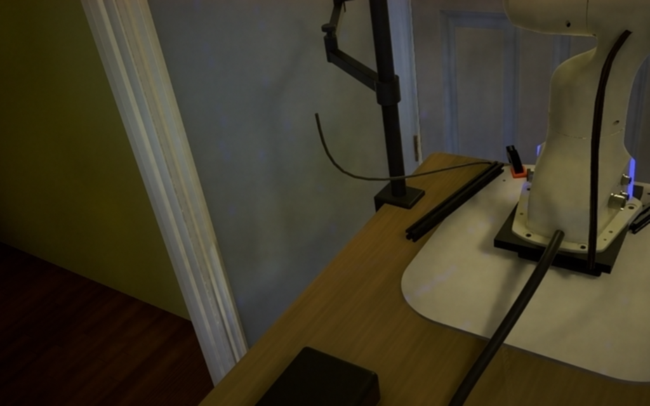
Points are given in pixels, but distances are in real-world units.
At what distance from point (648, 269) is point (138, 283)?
5.787 feet

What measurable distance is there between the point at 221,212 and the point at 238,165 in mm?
127

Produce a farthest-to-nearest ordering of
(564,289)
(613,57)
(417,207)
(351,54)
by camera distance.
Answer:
(351,54) → (417,207) → (564,289) → (613,57)

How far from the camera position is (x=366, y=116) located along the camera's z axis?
2.105m

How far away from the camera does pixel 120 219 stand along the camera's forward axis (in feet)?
6.913

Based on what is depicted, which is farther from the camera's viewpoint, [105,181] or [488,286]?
[105,181]

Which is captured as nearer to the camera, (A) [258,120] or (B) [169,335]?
(A) [258,120]

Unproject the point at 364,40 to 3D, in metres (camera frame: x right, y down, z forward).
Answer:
(0.124, -0.507, 2.002)

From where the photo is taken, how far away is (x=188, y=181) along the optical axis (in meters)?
1.479

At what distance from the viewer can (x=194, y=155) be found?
149.0 cm

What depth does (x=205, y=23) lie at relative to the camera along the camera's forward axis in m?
1.437

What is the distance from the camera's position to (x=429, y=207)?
117.4 cm

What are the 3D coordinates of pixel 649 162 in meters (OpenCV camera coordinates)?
(0.935, -0.118, 1.854)

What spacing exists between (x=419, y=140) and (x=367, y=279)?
132.5 centimetres

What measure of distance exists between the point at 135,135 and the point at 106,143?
0.556 m

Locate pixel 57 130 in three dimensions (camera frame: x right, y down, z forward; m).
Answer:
(-0.846, -0.228, 2.032)

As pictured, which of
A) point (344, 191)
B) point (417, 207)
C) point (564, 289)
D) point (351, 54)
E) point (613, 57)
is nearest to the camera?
point (613, 57)

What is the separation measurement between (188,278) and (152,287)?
0.692 m

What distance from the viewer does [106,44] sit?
1.288 m

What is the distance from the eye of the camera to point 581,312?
89.3cm

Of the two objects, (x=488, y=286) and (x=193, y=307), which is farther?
(x=193, y=307)

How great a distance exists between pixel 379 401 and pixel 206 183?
33.74 inches

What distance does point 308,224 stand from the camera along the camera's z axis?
1.949 metres
